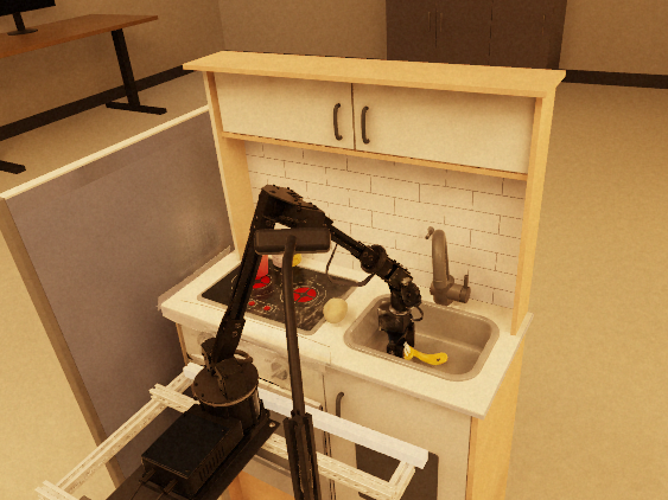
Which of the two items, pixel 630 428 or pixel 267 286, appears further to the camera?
pixel 630 428

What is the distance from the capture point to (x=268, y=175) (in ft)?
4.063

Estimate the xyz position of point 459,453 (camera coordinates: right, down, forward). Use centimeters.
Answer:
(20.1, 32.6, 93.9)

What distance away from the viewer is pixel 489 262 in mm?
1063

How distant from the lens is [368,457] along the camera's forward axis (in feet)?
3.493

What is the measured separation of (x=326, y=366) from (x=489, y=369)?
0.885 feet

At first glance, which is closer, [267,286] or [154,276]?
[267,286]

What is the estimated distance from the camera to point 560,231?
2.686 metres

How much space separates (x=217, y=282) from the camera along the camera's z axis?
4.011 ft

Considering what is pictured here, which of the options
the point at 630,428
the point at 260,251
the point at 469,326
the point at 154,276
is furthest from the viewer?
the point at 630,428

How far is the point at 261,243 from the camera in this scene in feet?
2.253

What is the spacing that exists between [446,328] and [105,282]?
0.710 meters

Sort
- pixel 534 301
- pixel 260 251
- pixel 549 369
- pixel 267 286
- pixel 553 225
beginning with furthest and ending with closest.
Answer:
pixel 553 225 → pixel 534 301 → pixel 549 369 → pixel 267 286 → pixel 260 251

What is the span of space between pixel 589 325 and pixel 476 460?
52.84 inches

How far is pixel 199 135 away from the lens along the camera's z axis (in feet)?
4.634

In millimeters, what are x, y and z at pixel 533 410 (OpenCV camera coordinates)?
(598, 483, 1763)

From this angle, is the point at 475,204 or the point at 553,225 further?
the point at 553,225

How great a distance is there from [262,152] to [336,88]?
285 mm

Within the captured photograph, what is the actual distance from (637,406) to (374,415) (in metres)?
1.134

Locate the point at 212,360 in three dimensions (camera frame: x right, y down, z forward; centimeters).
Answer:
(-17.8, 16.3, 86.2)

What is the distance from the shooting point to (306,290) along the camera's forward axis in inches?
46.20

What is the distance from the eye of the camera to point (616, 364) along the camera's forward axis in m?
1.912

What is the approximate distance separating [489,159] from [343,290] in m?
0.405
